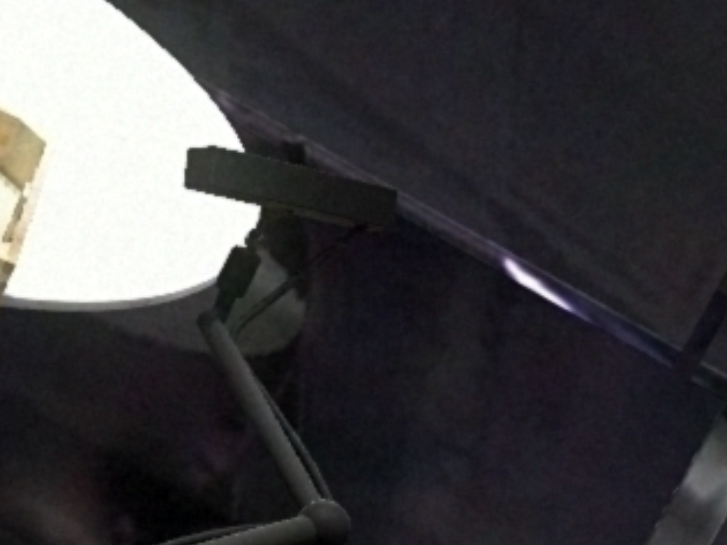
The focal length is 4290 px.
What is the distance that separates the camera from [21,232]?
3.398 m

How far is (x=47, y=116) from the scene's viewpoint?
3.780m

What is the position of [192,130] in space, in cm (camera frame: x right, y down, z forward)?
(-15.5, -12.9, 390.1)

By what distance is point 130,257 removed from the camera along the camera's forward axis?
3.587 metres

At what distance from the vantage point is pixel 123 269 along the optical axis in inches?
140.14

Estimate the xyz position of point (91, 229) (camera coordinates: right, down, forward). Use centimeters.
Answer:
(-22.9, -3.6, 360.2)

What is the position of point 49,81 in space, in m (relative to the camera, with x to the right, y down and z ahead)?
(-0.282, -0.171, 3.855)

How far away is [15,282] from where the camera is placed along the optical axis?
3442mm

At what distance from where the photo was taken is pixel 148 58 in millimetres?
4013

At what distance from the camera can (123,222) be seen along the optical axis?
143.51 inches

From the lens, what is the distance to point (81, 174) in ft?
12.136

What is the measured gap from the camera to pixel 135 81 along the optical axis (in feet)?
12.945
